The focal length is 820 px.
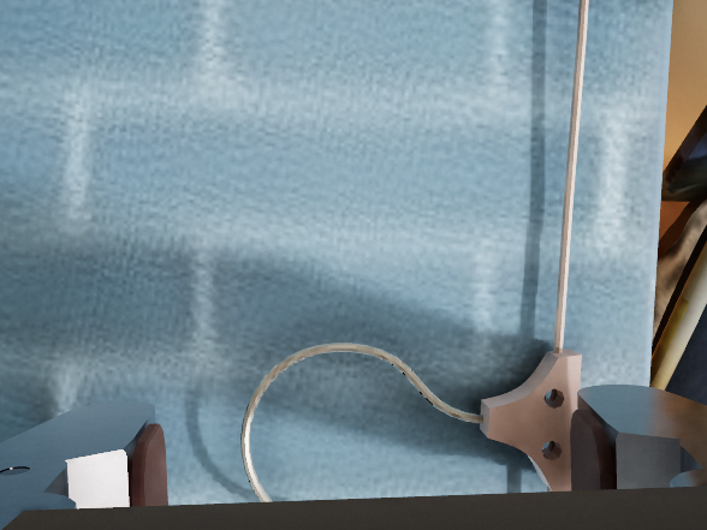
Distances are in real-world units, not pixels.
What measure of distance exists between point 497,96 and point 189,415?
0.121 m

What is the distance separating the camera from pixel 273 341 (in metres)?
0.226

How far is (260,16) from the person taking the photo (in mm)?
221

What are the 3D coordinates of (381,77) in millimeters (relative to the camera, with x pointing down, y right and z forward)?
(-51, 8, 222)

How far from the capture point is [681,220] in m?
0.710

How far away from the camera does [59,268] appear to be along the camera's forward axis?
22.5 centimetres

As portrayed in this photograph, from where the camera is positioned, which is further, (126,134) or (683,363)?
(683,363)

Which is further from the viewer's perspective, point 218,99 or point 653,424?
point 218,99

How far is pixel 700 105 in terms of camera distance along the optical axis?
1002mm

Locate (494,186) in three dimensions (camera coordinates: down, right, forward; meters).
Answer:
(-0.021, 0.039, 0.224)

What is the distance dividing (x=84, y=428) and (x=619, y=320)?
0.141m

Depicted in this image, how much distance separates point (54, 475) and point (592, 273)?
0.148 m

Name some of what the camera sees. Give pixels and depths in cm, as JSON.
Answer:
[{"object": "pale pink clothes hanger", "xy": [546, 418], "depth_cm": 21.3}]

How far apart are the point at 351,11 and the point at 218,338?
9.6 cm

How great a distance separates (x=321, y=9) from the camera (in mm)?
221

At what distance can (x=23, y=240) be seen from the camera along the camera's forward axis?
0.225m

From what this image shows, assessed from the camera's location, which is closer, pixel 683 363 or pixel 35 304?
pixel 35 304

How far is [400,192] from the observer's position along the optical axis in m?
0.224
